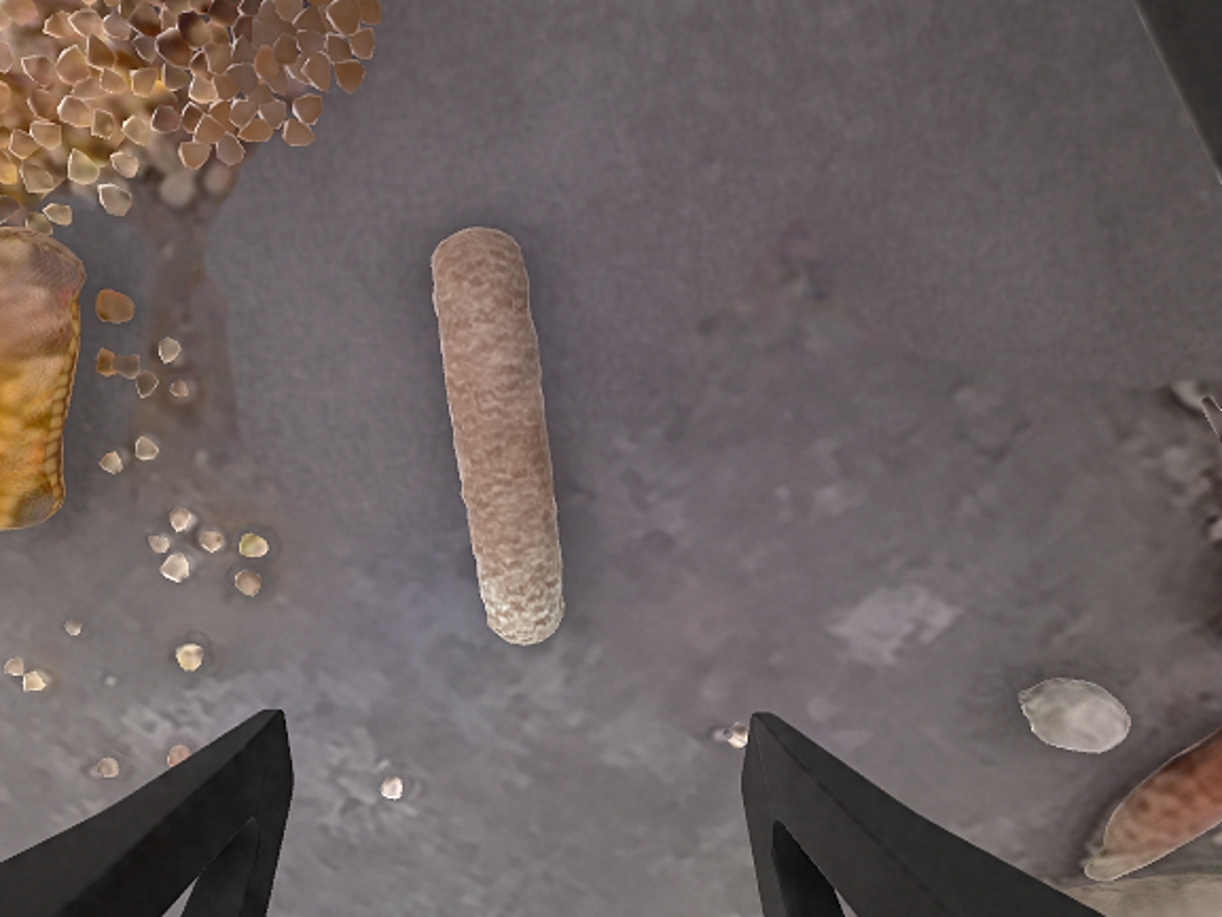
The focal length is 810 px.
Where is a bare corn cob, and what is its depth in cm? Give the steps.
Pixel: (500, 401)
Opposite edges: (472, 229), (532, 643)
Size in pixels = √((532 − 472)² + (643 − 229)²) = 418 px
Actual size ≈ 10.9 cm
Depth = focal length × actual size / size in pixels = 810 × 10.9 / 418 = 21.1 cm
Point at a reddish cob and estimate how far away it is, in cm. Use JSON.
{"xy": [1165, 816], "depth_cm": 25.3}
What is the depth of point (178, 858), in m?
0.081
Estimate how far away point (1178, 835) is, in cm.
25.2
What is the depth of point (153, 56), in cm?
20.7
